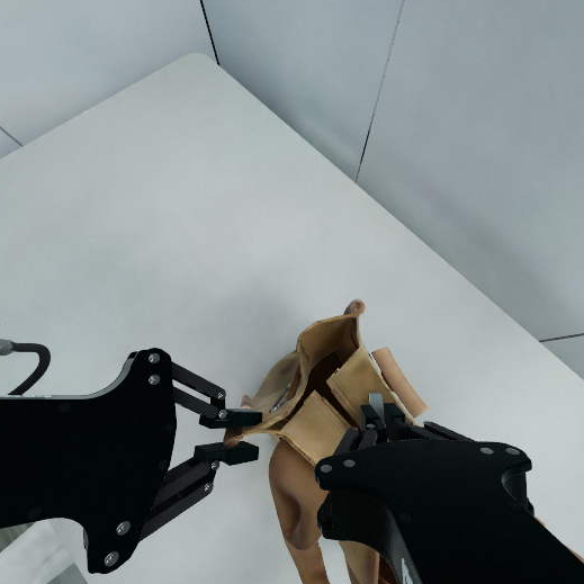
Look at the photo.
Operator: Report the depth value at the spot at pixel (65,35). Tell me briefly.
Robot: Looks like 47.2 cm.
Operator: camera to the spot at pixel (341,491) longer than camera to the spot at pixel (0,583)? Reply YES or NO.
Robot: NO.
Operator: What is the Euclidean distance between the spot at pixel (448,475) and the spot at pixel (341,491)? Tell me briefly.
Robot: roughly 4.1 cm
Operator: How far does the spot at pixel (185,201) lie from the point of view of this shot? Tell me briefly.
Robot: 46.2 cm.
